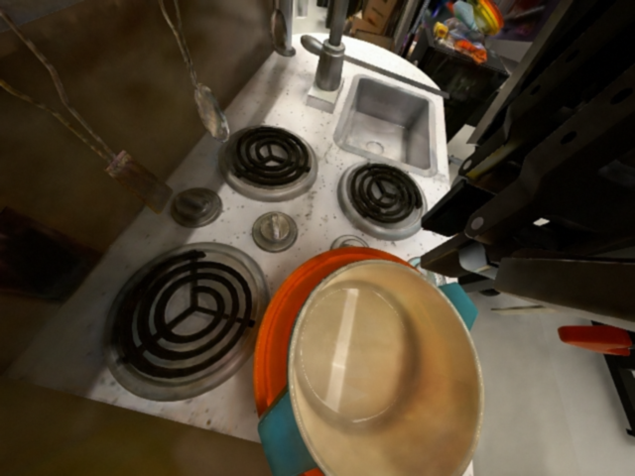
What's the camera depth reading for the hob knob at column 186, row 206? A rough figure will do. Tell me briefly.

Its depth is about 21cm.

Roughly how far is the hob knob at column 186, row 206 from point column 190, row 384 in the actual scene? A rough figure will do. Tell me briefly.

Somewhere around 17cm.

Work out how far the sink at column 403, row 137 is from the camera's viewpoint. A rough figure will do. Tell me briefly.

46cm from the camera.

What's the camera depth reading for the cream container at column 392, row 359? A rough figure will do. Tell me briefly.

That's 17cm.

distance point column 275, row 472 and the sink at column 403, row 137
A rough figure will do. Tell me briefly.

Around 56cm, point to point.

